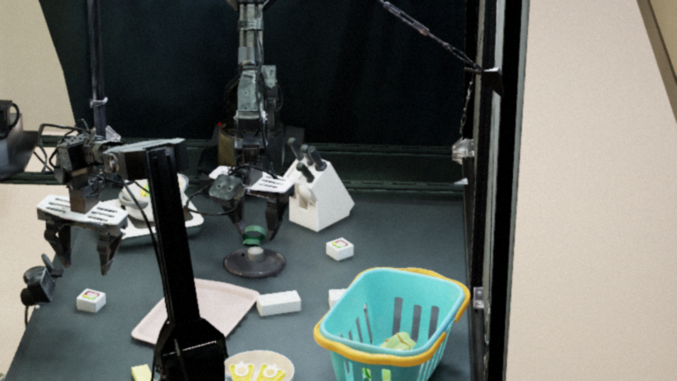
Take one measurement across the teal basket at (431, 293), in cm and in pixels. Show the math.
True size: about 21.0 cm
Edge pixels: (316, 324), (452, 324)
Size in the image = 452 - 316 = 136 px
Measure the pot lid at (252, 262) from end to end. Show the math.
True size: about 11.3 cm
Edge pixels: (223, 262), (286, 262)
Size in the image = 286 - 223 = 63 px
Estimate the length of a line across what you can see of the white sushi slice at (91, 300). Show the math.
True size: about 4.9 cm
Edge pixels: (76, 298), (104, 303)
Size in the image = sqrt((104 - 76)^2 + (303 - 298)^2) = 28 px
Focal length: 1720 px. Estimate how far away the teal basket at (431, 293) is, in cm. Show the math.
Distance = focal length * true size / size in the image = 1720 * 21.0 / 136 = 265.6 cm
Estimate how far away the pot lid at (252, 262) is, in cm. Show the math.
Distance = focal length * true size / size in the image = 1720 * 11.3 / 63 = 308.5 cm
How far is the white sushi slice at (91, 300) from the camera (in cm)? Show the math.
Distance = focal length * true size / size in the image = 1720 * 4.9 / 28 = 301.0 cm
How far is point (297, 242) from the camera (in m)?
3.172
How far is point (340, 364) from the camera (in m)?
2.660
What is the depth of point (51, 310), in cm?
294.5
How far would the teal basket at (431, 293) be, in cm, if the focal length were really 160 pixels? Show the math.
Distance = focal length * true size / size in the image = 160 * 21.0 / 136 = 24.7 cm
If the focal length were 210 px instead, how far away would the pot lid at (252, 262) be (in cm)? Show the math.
Distance = focal length * true size / size in the image = 210 * 11.3 / 63 = 37.7 cm
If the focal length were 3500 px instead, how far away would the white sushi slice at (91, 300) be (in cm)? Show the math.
Distance = focal length * true size / size in the image = 3500 * 4.9 / 28 = 612.5 cm
